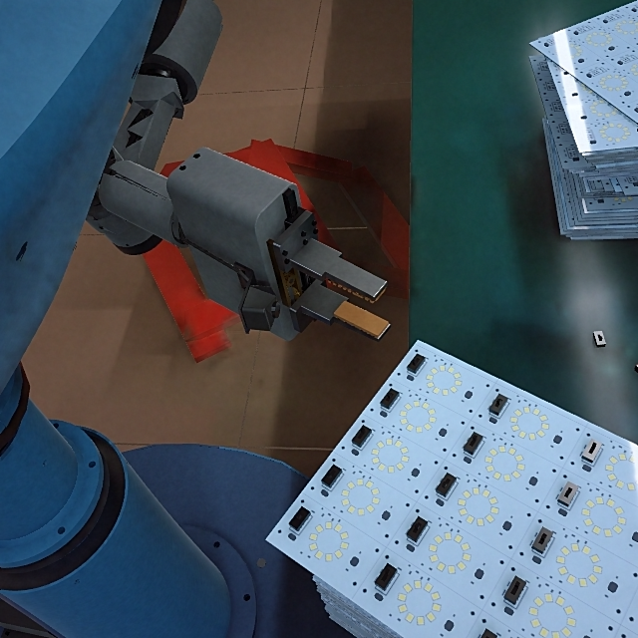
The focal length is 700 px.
farther of the panel near <590, 127> and the spot at <143, 135>: the spot at <143, 135>
the spot at <194, 538> to the panel near <590, 127> dist: 74 centimeters
the spot at <573, 166> → the spot at <278, 501> length: 64 centimeters
the spot at <515, 619> z-depth: 36 centimeters
real distance the spot at <143, 135> to the spot at <515, 619>: 52 centimeters
the spot at <573, 166> depth estimate: 57 centimeters
the spot at <193, 449> depth value: 108 centimeters
